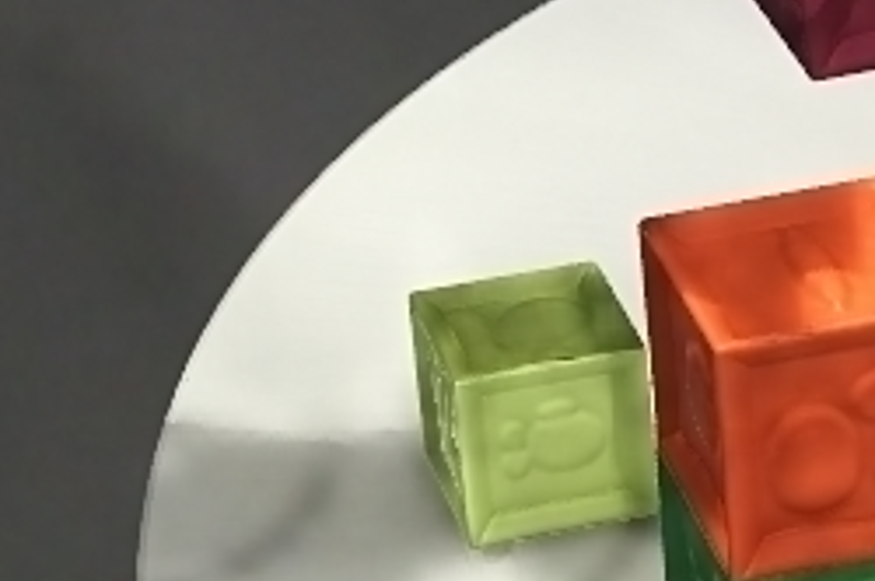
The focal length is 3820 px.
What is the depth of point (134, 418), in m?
2.233
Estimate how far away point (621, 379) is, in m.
1.032
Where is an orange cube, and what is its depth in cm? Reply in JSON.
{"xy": [792, 467], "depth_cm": 72.1}
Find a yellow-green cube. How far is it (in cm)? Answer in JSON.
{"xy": [509, 369], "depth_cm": 102.1}
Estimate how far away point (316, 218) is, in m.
1.223
